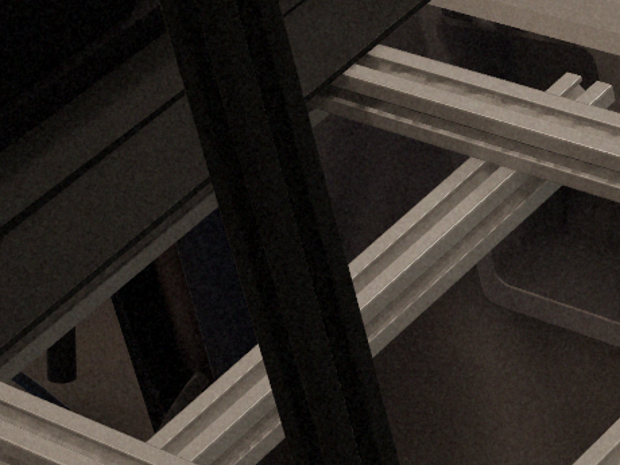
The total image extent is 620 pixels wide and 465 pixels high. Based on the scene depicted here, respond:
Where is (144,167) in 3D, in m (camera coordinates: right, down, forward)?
(-0.054, -0.021, 1.005)

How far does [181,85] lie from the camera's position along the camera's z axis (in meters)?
1.04

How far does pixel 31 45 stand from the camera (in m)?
1.03

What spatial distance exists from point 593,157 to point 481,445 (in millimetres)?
579

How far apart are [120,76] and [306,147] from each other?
1.031 ft

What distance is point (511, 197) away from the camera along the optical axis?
1010 mm

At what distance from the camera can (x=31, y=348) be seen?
100.3 centimetres

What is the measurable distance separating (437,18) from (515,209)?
1.124 feet

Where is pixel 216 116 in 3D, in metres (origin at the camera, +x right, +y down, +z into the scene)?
(-0.023, -0.028, 0.739)

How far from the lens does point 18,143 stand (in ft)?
3.37

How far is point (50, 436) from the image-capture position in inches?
36.05

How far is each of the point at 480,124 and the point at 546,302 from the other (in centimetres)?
41.6

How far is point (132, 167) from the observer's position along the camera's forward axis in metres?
1.01

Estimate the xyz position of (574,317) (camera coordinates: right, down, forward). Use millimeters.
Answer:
(121, 39, 1395)

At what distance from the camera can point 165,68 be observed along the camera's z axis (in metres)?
1.05

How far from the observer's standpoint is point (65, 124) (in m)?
1.03
